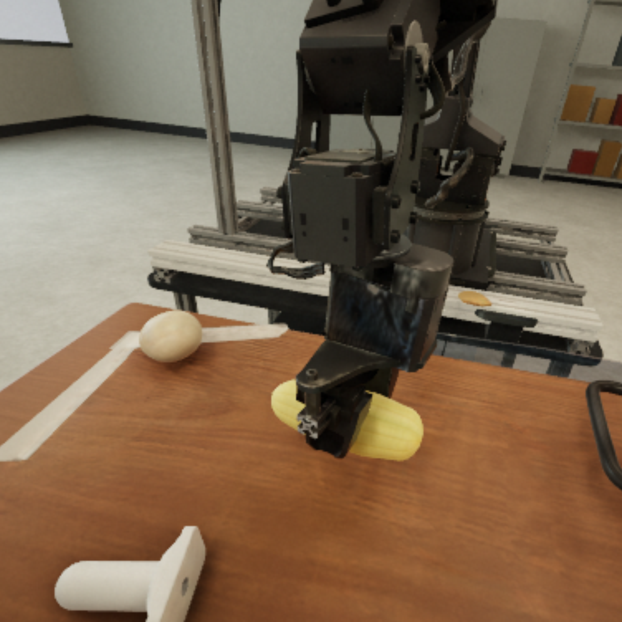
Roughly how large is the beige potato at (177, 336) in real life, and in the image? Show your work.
Actual span: about 4.5 cm
Edge pixels: (139, 336), (201, 336)
Apparent span = 201 - 139 = 62 px
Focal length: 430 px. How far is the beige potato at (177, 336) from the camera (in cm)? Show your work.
Distance = focal length * actual span / apparent span = 430 * 4.5 / 62 = 31.2 cm
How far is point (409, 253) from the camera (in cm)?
17.8
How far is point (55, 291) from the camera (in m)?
1.759
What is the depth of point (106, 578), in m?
0.183
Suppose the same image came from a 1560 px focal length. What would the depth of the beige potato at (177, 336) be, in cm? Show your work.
Distance = focal length * actual span / apparent span = 1560 * 4.5 / 62 = 113.2 cm
